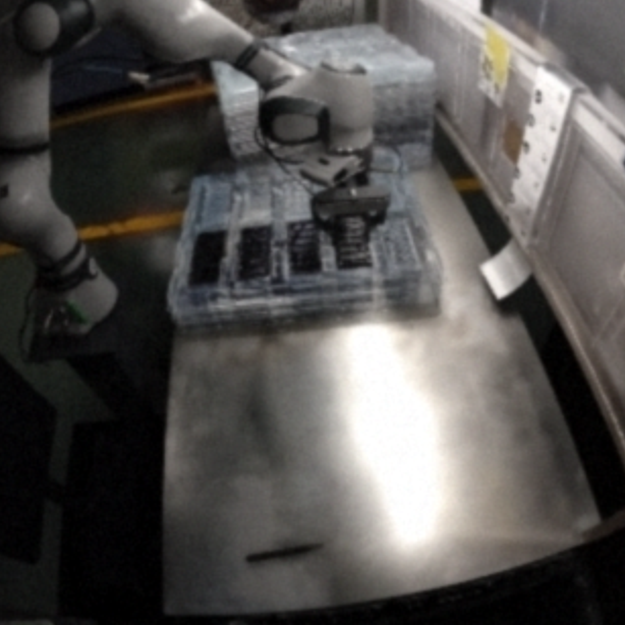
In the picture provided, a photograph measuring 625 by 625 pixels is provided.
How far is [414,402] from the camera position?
0.78 meters

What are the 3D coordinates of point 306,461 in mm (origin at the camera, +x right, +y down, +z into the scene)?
(-11, 249, 735)

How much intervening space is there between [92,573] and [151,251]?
1664 millimetres

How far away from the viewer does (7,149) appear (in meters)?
0.64

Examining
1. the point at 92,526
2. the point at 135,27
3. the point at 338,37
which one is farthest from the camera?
the point at 338,37

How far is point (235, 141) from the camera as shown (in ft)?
3.27

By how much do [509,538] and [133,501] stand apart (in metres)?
0.83

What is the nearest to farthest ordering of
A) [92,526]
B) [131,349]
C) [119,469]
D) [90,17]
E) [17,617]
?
[90,17] → [17,617] → [92,526] → [119,469] → [131,349]

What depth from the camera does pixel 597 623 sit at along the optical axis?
0.51 meters

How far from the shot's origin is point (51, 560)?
50.34 inches

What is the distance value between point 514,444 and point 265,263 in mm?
561

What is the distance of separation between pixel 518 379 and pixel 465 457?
0.19 meters

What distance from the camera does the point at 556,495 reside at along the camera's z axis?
639 mm

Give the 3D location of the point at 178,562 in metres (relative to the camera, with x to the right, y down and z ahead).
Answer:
(-0.216, 0.404, 0.635)

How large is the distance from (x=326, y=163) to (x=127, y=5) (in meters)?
0.39

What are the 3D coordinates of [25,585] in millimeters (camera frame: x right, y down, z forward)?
(-1033, 1001, 1212)

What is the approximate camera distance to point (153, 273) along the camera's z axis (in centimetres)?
211.2

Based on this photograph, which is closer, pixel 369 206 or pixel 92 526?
pixel 369 206

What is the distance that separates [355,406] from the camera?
790mm

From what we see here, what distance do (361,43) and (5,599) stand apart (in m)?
2.19

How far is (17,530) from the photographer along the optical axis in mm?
687

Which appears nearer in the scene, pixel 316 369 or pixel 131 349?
pixel 316 369

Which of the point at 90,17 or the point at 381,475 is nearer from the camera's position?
the point at 90,17
